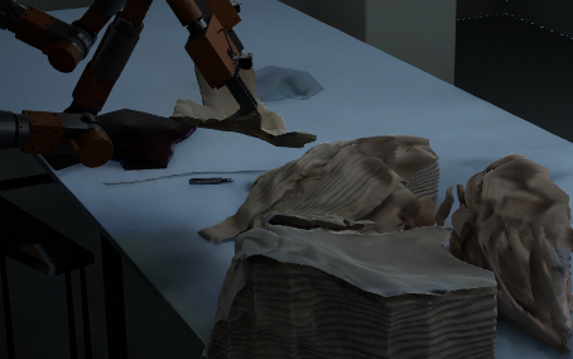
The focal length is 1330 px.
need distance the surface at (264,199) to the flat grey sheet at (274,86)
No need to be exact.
1.0 metres
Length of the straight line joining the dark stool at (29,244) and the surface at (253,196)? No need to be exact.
0.7 metres
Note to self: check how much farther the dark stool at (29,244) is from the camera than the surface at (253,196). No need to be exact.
0.5 metres
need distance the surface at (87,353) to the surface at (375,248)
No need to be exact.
1.2 metres
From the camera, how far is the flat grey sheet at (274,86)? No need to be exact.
3.7 metres
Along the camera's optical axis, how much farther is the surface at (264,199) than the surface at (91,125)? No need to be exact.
0.5 metres
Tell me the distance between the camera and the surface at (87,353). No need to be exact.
3.3 metres
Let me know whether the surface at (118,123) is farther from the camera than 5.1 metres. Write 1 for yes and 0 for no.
0
